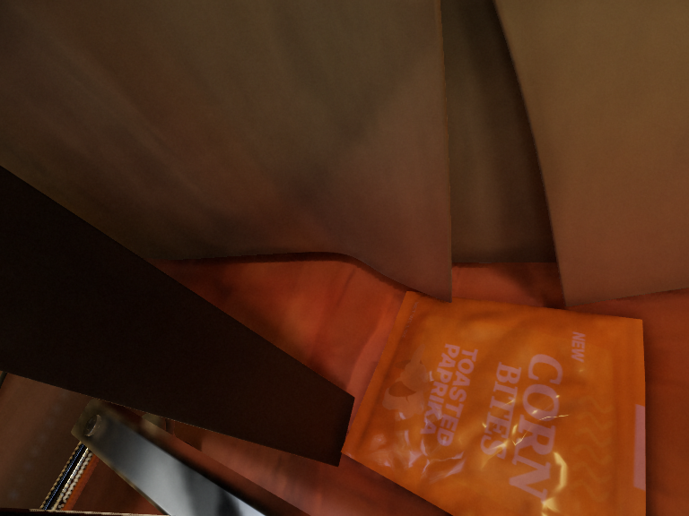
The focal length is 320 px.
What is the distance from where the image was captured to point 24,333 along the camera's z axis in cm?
8.6

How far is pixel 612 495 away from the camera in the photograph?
167 millimetres

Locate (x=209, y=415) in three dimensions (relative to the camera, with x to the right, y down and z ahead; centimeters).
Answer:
(-6.3, 7.3, 14.1)

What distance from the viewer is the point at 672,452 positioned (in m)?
0.178

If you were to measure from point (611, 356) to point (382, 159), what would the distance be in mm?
169

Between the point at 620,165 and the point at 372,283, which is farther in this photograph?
the point at 372,283

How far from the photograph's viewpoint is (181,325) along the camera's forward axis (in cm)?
13.1

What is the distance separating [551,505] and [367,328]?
0.159 meters

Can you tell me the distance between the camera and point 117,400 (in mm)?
108

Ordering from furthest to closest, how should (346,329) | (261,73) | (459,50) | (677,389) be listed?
(346,329)
(677,389)
(261,73)
(459,50)

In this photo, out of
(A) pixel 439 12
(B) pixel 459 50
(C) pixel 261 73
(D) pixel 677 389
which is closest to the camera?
(A) pixel 439 12

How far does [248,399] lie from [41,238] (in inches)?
4.57

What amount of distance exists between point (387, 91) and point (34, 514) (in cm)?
18.4

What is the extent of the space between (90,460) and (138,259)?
7.70 inches

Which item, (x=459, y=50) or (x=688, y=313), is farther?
(x=688, y=313)

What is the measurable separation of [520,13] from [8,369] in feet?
0.674

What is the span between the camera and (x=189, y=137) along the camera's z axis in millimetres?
232

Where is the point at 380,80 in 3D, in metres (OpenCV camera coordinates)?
(0.015, -0.078, 0.143)

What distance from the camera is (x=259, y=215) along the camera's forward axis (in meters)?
0.300

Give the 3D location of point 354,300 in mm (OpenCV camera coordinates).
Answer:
(7, 42, 315)

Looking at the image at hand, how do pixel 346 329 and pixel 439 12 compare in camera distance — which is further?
pixel 346 329

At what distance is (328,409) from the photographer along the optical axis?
226 millimetres

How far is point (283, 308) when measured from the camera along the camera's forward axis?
0.350m
